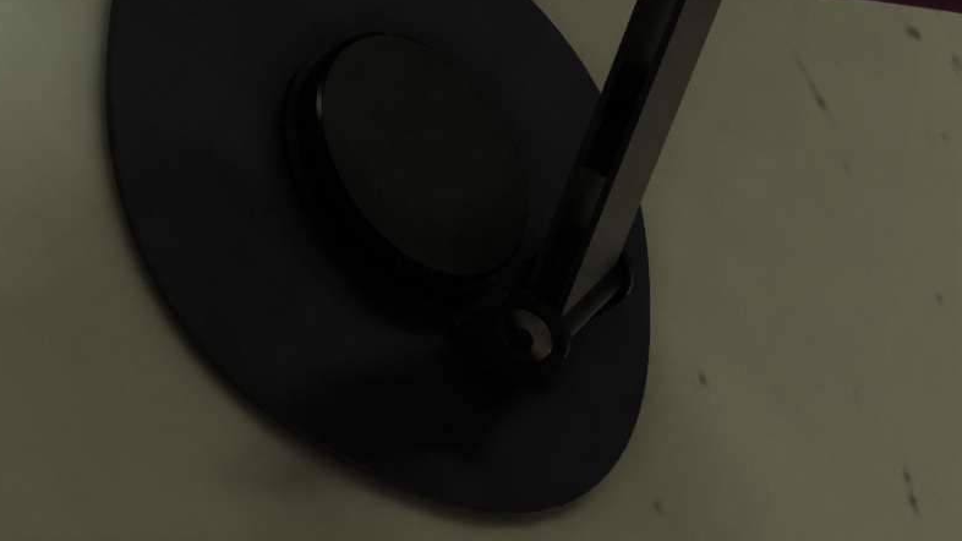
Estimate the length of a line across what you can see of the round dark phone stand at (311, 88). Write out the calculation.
Actual size ≈ 6.5 cm
Edges: (107, 46), (658, 160)
Apparent size = √((658 − 107)² + (160 − 46)²) = 563 px
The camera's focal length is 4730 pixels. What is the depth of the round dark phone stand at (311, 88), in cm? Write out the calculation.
Depth = focal length × actual size ÷ apparent size = 4730 × 6.5 ÷ 563 = 54.6 cm
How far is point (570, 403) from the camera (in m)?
0.568
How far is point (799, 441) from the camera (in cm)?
59.6
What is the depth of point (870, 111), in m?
0.639
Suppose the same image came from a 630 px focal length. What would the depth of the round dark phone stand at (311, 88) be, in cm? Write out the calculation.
Depth = focal length × actual size ÷ apparent size = 630 × 6.5 ÷ 563 = 7.3 cm
